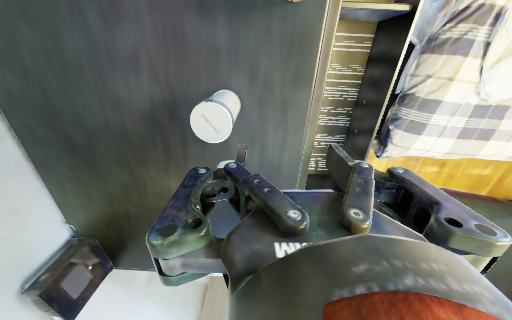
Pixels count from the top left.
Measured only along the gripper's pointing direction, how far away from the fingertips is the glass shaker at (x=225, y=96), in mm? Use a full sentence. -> The along-axis distance from the fingertips to the glass shaker at (x=225, y=96) works out to 78 mm.
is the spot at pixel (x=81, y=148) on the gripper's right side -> no
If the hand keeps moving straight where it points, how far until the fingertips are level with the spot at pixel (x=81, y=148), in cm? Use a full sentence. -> The forward offset of the spot at pixel (x=81, y=148) from the gripper's fingertips along the gripper's pointing direction is 14.2 cm.
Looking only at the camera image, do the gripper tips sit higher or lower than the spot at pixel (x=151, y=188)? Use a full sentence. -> In the camera image, the gripper tips appear higher than the spot at pixel (x=151, y=188).
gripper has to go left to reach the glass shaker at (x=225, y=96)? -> yes
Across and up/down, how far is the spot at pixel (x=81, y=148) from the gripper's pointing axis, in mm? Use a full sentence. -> The alignment correction needed for the spot at pixel (x=81, y=148) in the gripper's frame is 321 mm to the left and 56 mm down.
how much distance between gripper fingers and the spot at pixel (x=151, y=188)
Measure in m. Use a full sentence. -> The straight-line distance between the gripper tips and the spot at pixel (x=151, y=188) is 0.295 m.
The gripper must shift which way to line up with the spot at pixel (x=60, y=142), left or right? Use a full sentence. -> Aligning the TCP with the spot at pixel (x=60, y=142) requires a shift to the left.
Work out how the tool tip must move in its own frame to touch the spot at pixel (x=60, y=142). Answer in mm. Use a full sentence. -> In the gripper frame, the offset from the fingertips to the spot at pixel (x=60, y=142) is 352 mm to the left, 46 mm down and 143 mm forward.
